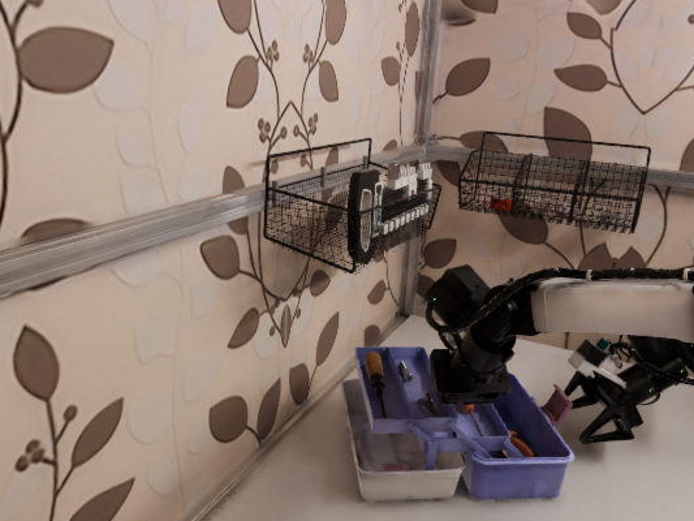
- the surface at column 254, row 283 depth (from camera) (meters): 0.938
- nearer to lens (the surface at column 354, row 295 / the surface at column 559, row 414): surface at column 559, row 414
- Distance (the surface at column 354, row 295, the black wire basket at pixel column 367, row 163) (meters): 0.294
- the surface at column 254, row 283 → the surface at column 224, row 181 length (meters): 0.179
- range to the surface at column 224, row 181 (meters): 0.825
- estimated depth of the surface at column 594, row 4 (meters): 1.289
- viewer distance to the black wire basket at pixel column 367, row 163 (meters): 1.166
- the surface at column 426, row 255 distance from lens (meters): 1.586
